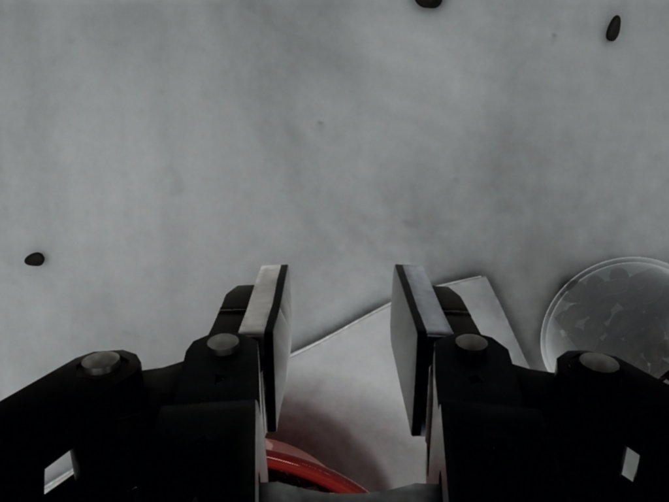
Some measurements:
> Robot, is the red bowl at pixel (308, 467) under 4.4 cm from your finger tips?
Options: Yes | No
No
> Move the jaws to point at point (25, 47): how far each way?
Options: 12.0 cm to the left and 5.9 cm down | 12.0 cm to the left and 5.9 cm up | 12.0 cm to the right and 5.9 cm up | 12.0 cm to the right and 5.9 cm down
12.0 cm to the left and 5.9 cm up
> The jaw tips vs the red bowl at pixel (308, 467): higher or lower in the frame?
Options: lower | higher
higher
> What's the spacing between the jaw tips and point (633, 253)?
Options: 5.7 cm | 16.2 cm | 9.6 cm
16.2 cm
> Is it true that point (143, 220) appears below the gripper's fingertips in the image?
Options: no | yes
no
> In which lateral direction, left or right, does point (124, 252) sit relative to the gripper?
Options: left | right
left
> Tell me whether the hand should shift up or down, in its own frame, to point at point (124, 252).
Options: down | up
down
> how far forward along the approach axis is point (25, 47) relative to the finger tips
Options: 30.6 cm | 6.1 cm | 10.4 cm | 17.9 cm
10.4 cm
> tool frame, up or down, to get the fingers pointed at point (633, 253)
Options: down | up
down
